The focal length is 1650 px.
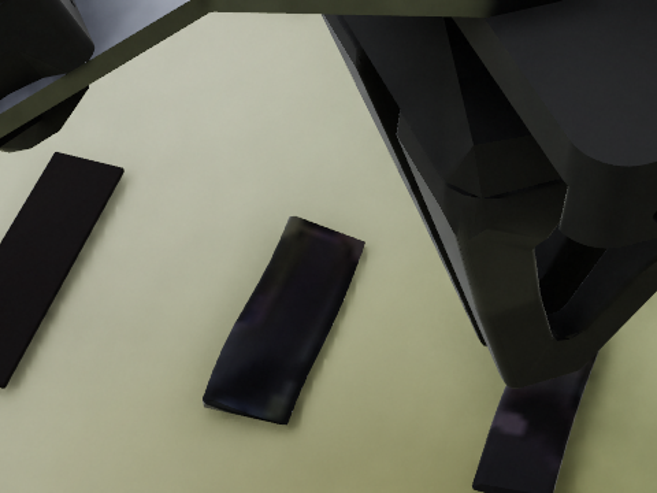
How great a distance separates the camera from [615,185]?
0.177 m

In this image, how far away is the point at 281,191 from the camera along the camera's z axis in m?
0.329

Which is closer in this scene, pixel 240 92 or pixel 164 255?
pixel 164 255

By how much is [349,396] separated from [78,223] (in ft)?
0.213

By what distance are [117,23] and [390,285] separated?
0.439 feet

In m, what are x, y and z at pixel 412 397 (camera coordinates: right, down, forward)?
(0.015, 0.027, 0.295)

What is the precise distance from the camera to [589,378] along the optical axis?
0.984 ft

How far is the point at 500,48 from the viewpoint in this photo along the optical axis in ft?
0.618

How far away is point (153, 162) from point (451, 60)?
135 mm

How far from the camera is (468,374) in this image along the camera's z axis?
29.9 cm

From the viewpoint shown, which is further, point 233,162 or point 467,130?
point 233,162

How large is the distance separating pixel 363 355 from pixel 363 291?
0.051 feet

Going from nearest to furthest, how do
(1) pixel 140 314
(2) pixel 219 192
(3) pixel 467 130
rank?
1. (3) pixel 467 130
2. (1) pixel 140 314
3. (2) pixel 219 192

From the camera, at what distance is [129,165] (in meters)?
0.333

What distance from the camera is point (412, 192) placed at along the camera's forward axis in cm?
25.4

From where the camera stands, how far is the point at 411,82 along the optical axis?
21.7cm

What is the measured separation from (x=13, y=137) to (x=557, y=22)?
0.215 feet

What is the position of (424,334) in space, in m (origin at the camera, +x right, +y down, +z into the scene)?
(0.018, 0.016, 0.305)

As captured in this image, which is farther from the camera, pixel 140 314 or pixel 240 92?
pixel 240 92

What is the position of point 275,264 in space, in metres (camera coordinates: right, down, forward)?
(-0.010, 0.003, 0.311)

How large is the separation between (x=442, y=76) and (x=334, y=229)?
11.4 cm

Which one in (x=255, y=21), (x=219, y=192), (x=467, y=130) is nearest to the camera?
(x=467, y=130)

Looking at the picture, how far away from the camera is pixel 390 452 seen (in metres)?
0.287
